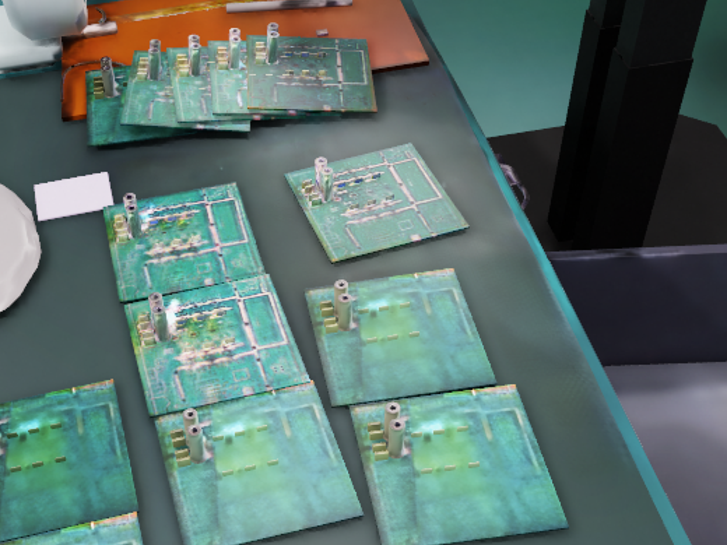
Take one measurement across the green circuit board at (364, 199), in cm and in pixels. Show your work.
Physical size ≈ 12.1 cm
Edge pixels: (306, 215), (437, 181)
Apparent size = √((437 − 306)² + (215 − 181)²) = 135 px
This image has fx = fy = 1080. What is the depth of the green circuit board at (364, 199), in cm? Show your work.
Depth = focal length × physical size / apparent size = 1080 × 12.1 / 135 = 96.8 cm
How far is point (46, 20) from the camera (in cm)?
105.3
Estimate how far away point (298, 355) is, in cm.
82.1
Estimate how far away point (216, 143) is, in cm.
101.8
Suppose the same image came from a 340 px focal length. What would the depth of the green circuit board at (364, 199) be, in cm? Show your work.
Depth = focal length × physical size / apparent size = 340 × 12.1 / 135 = 30.5 cm
